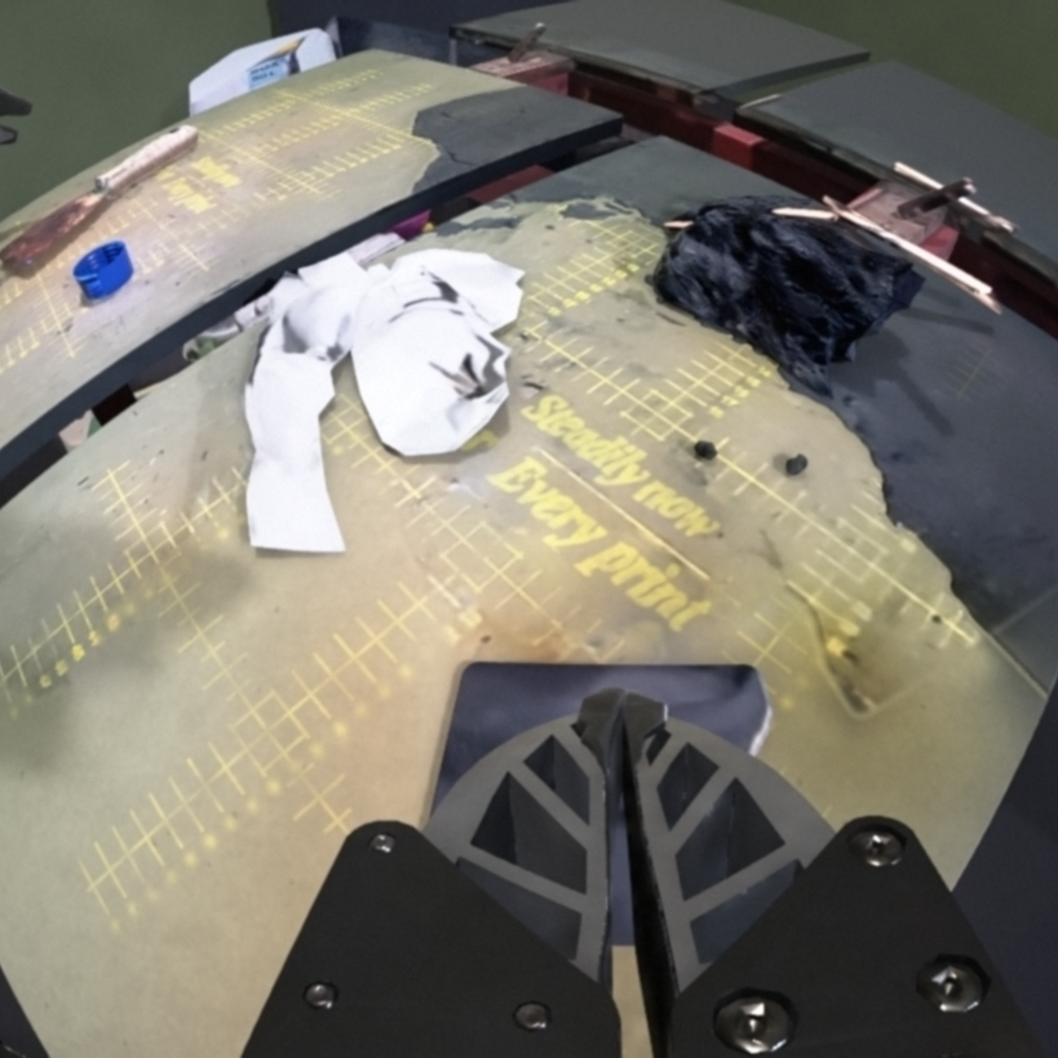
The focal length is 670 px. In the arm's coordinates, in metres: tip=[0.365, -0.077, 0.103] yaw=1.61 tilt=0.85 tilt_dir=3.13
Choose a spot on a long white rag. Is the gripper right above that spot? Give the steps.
Long white rag: pixel (295, 353)
Spot straight below the gripper: (592, 812)
Error right in the picture ≈ -0.140 m
Error up in the picture ≈ 0.200 m
Picture right, in the arm's axes = (cos(yaw), sin(yaw)) = (cos(1.61), sin(1.61)) = (-0.039, 0.999)
Picture up, in the arm's axes = (-sin(yaw), cos(yaw)) = (-0.999, -0.039)
Move = error right * picture right + error up * picture up = -0.140 * (-0.039, 0.999) + 0.200 * (-0.999, -0.039) = (-0.194, -0.148) m
Goal = tip + move = (0.365, -0.077) + (-0.194, -0.148) = (0.171, -0.225) m
Length of the move = sqrt((-0.194)^2 + (-0.148)^2) = 0.244 m
Lined up (within 0.02 m)? 0.244 >= 0.02, so no
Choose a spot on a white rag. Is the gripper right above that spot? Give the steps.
White rag: pixel (413, 329)
Spot straight below the gripper: (592, 812)
Error right in the picture ≈ -0.081 m
Error up in the picture ≈ 0.206 m
Picture right, in the arm's axes = (cos(yaw), sin(yaw)) = (cos(1.61), sin(1.61)) = (-0.039, 0.999)
Picture up, in the arm's axes = (-sin(yaw), cos(yaw)) = (-0.999, -0.039)
Move = error right * picture right + error up * picture up = -0.081 * (-0.039, 0.999) + 0.206 * (-0.999, -0.039) = (-0.203, -0.089) m
Goal = tip + move = (0.365, -0.077) + (-0.203, -0.089) = (0.162, -0.166) m
Length of the move = sqrt((-0.203)^2 + (-0.089)^2) = 0.222 m
Lined up (within 0.02 m)? 0.222 >= 0.02, so no
